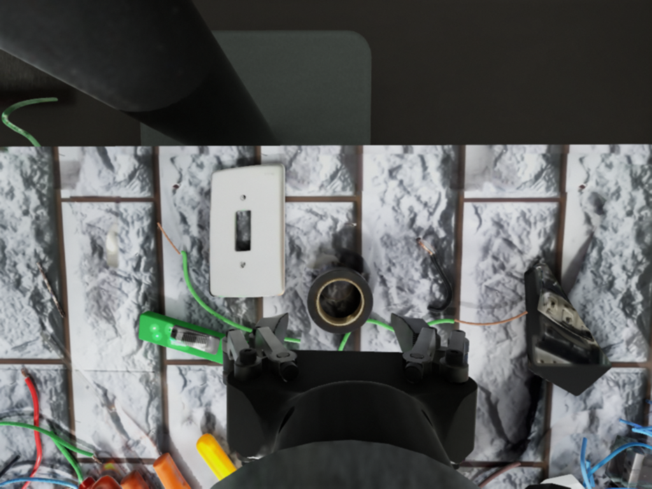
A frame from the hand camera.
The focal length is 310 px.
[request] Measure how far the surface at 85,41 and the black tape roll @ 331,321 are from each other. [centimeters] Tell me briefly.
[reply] That's roughly 26.1 centimetres.
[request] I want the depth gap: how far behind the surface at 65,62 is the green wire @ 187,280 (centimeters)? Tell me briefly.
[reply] The gap is 8.1 centimetres.
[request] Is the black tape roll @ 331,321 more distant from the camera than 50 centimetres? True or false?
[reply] False
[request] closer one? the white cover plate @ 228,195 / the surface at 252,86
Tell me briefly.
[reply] Should be the white cover plate @ 228,195.
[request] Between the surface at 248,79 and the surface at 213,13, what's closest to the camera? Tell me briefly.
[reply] Closer: the surface at 248,79
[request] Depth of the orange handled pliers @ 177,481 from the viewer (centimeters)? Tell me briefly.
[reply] About 29.3 centimetres.
